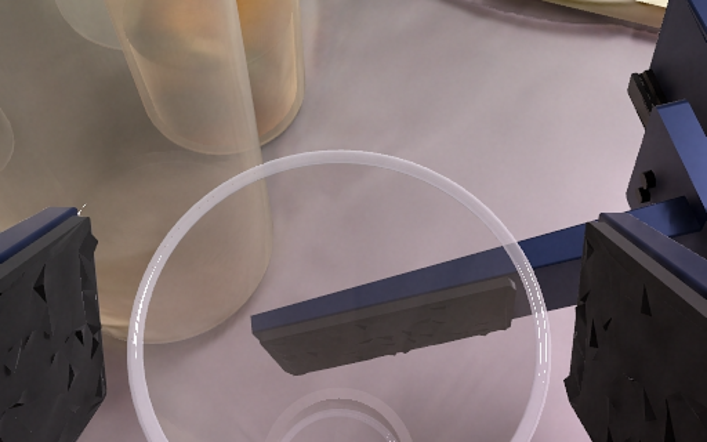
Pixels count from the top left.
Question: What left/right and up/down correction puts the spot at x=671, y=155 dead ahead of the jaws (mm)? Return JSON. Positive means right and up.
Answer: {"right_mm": 64, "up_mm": 12}

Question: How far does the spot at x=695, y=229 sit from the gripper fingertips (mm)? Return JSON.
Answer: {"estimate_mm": 76}

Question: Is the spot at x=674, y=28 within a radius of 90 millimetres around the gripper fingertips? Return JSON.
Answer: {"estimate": false}

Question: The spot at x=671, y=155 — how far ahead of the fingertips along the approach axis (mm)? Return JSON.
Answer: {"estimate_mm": 48}

